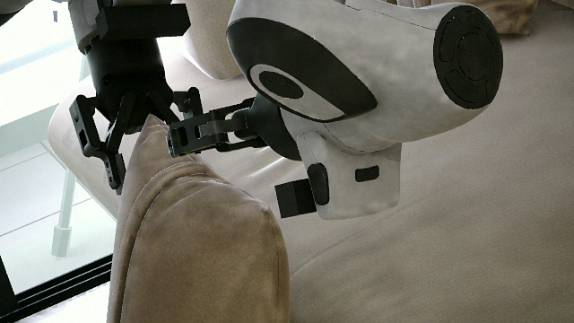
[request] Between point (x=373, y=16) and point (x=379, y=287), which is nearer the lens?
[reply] point (x=373, y=16)
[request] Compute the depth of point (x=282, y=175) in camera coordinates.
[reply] 2.02 meters
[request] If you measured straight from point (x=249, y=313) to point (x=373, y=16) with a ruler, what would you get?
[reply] 0.50 meters
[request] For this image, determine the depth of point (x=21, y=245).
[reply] 3.16 meters
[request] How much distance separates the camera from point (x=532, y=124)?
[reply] 1.95 meters
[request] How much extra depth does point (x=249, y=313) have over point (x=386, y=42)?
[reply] 0.43 meters
